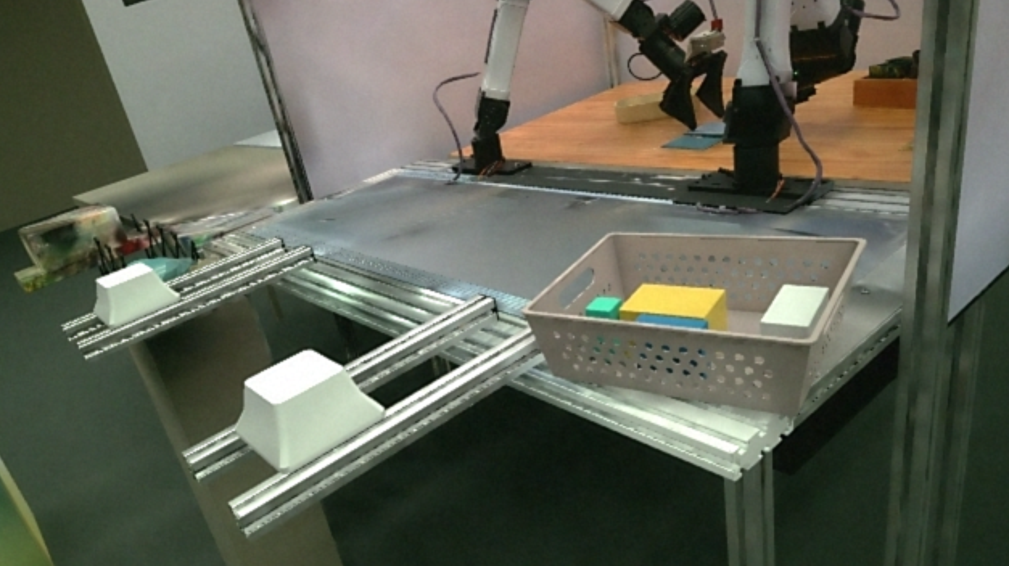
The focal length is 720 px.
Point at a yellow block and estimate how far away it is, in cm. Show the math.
Location: (683, 303)
Edge pixels: (627, 300), (727, 310)
Apparent span = sqrt((727 - 627)^2 + (310 - 300)^2) = 100 px
Actual span: about 9.4 cm
Distance from the camera = focal length * actual span / apparent span = 720 * 9.4 / 100 = 67.7 cm
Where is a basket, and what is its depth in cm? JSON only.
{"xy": [620, 258], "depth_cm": 84.4}
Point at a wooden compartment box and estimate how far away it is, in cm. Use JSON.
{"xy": [901, 90], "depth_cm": 129.1}
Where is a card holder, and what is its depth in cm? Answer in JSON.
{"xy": [713, 129], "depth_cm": 142.8}
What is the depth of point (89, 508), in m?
2.140
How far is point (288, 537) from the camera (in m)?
1.527
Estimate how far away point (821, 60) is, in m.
1.172
